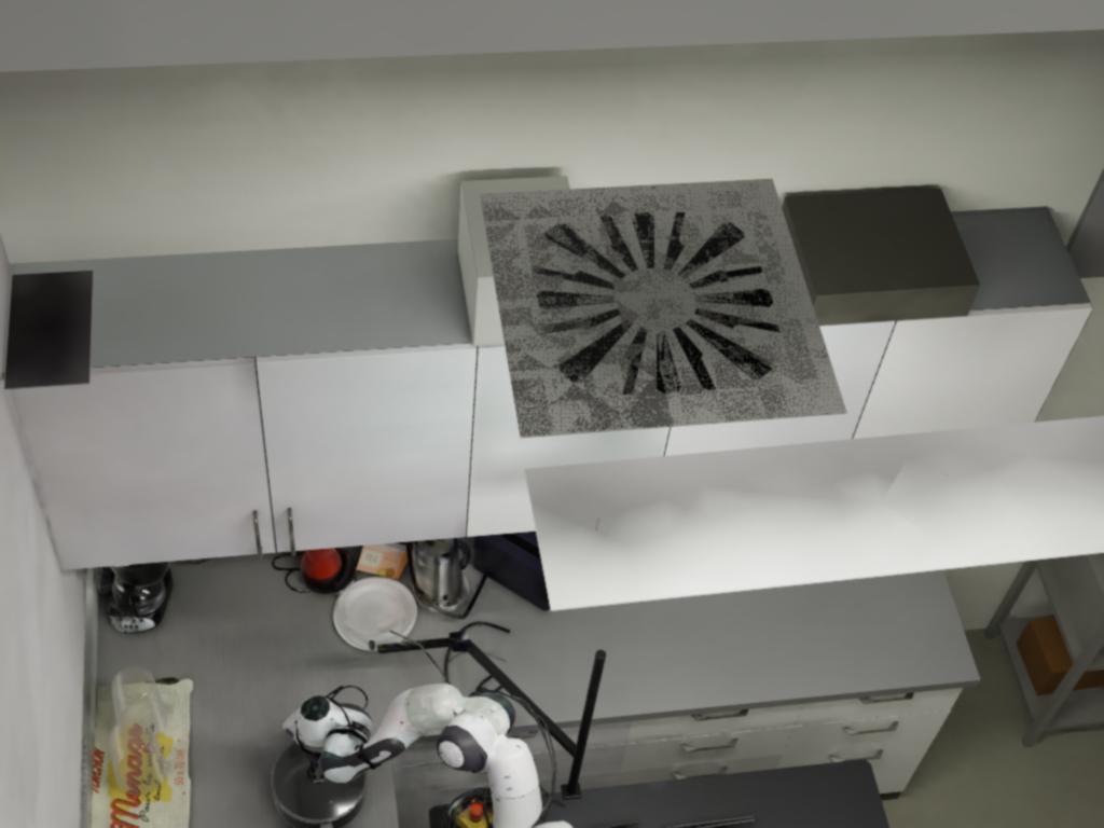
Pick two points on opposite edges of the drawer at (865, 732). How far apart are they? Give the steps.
Physical size ≈ 47.8 cm
Opposite edges: (789, 740), (943, 724)
Apparent size = √((943 − 789)² + (740 − 724)²) = 155 px
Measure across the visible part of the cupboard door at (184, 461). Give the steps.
Physical size ≈ 51.9 cm
Opposite edges: (35, 472), (266, 456)
Apparent size = √((266 − 35)² + (472 − 456)²) = 232 px
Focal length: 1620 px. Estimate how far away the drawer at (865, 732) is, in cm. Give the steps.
Distance from the camera = focal length × physical size / apparent size = 1620 × 47.8 / 155 = 499.6 cm
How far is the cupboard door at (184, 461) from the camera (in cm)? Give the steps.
Distance from the camera = focal length × physical size / apparent size = 1620 × 51.9 / 232 = 362.4 cm
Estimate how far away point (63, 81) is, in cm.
324.5
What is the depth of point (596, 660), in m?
3.676
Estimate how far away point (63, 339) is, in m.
2.812
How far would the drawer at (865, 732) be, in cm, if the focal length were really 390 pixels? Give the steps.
Distance from the camera = focal length × physical size / apparent size = 390 × 47.8 / 155 = 120.3 cm
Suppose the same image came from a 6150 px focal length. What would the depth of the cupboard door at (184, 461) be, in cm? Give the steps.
Distance from the camera = focal length × physical size / apparent size = 6150 × 51.9 / 232 = 1375.8 cm
